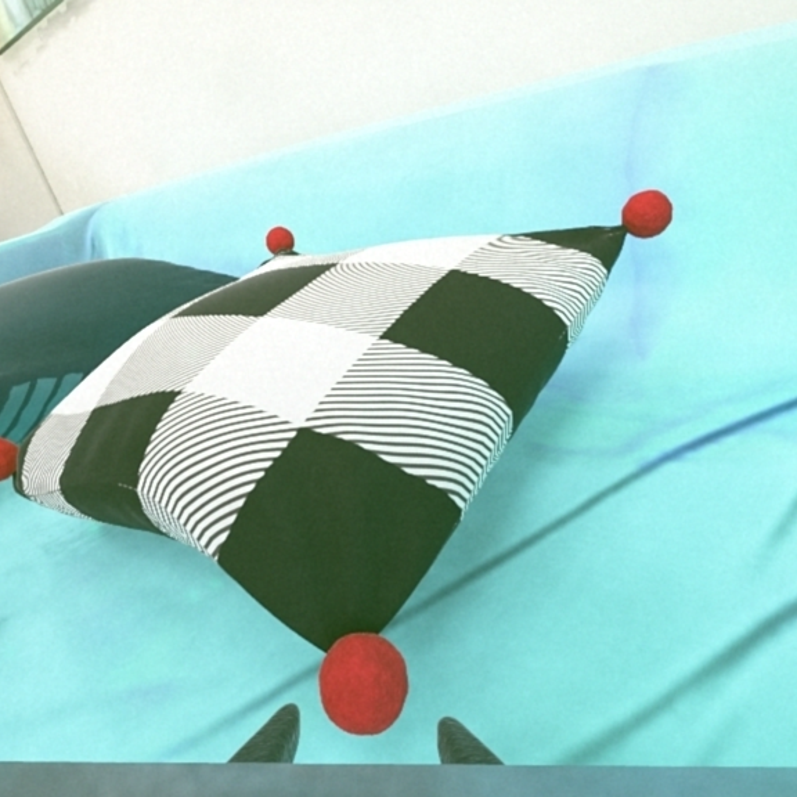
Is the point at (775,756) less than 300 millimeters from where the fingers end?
Yes.

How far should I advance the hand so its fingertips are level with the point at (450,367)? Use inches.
Around 3.5 inches.

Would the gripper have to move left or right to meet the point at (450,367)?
Right.

